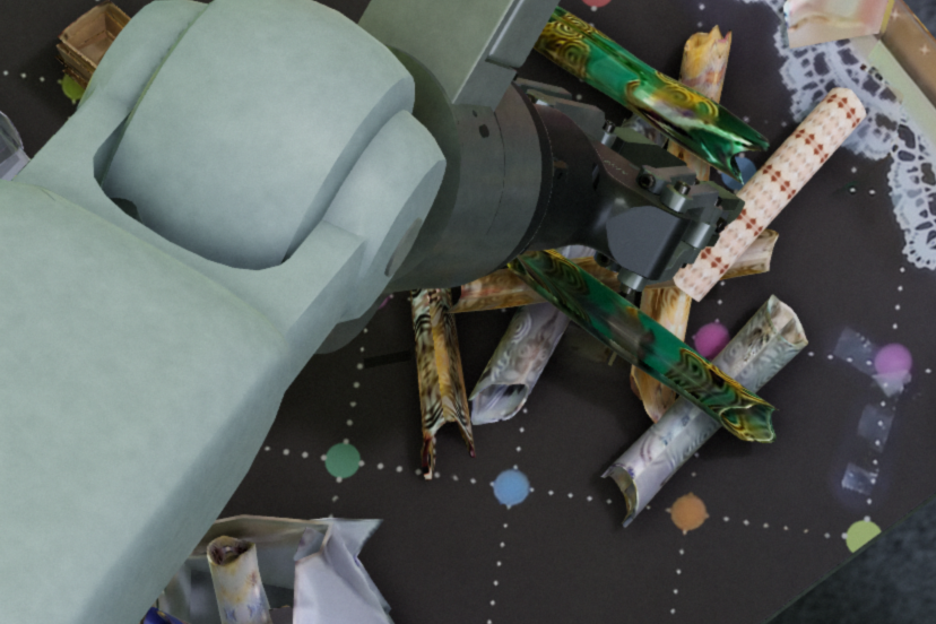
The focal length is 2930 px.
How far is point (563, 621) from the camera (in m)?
1.126
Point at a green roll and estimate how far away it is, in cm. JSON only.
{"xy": [640, 80], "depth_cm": 114.9}
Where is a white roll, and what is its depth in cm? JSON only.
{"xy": [503, 382], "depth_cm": 113.8}
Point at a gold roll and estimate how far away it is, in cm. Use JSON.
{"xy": [429, 335], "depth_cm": 114.6}
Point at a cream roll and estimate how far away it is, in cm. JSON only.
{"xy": [707, 269], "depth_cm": 109.7}
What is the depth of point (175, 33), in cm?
80.7
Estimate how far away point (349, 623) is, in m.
1.088
